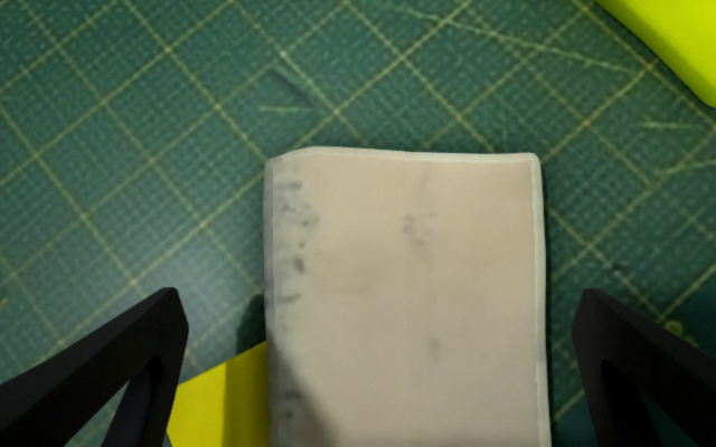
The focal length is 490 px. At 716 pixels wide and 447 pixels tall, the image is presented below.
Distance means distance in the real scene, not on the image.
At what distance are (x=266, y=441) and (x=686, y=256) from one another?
0.398 ft

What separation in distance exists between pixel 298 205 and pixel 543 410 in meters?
0.078

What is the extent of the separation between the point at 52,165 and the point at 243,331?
0.253 ft

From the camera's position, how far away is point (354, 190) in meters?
0.126

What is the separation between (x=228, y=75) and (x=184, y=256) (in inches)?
2.21

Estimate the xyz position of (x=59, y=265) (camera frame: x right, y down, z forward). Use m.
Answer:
(-0.086, 0.012, 0.140)

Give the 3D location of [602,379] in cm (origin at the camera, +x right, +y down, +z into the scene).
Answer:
(4.8, 3.1, 9.7)

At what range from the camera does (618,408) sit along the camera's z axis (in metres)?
0.093

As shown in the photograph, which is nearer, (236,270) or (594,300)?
(594,300)

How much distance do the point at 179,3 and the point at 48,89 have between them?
0.159 feet

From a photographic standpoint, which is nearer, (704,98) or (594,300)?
(594,300)

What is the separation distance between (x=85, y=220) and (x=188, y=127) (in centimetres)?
4.0

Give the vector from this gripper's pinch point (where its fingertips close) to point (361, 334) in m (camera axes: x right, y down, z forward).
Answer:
(-0.003, 0.008, 0.008)

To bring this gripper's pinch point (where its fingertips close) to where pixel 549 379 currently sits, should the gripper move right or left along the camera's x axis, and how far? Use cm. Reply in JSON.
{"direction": "right", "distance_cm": 4.6}

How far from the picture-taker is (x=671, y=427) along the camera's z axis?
124mm

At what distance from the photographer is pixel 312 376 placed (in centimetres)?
11.7

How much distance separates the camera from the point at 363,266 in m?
0.122

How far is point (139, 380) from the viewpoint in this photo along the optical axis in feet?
0.326

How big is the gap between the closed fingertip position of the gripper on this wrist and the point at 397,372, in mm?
19

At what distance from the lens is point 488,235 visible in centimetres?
12.3

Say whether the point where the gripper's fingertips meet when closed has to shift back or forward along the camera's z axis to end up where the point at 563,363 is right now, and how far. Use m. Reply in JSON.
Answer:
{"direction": "forward", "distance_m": 0.018}

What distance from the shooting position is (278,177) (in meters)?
0.129

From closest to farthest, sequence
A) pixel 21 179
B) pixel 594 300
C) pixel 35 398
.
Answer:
pixel 35 398
pixel 594 300
pixel 21 179

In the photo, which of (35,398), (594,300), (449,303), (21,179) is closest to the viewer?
(35,398)

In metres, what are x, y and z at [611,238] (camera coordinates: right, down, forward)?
(0.069, 0.004, 0.133)

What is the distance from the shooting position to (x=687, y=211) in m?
0.133

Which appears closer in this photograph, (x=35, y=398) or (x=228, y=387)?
(x=35, y=398)
